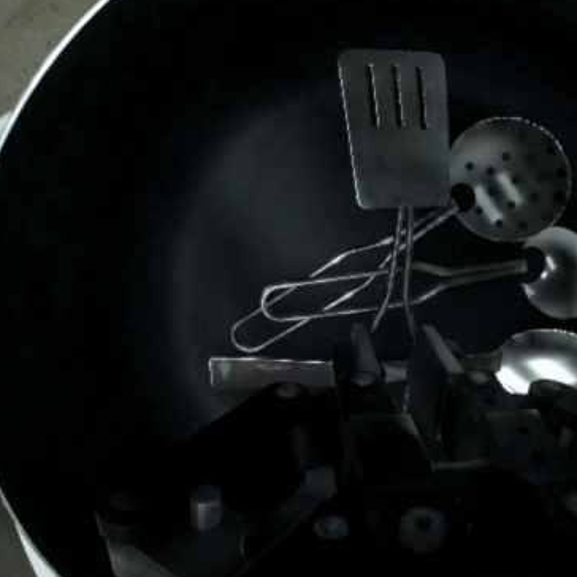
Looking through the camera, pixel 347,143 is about nineteen centimetres away.
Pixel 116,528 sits seven centimetres from the camera.
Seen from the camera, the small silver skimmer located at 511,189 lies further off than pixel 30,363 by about five centimetres.
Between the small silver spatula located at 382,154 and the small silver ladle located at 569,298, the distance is eleven centimetres.
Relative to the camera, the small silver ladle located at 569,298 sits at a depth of nineteen centimetres.
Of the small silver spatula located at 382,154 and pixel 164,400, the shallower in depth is the small silver spatula located at 382,154.
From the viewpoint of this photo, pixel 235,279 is twenty centimetres away.
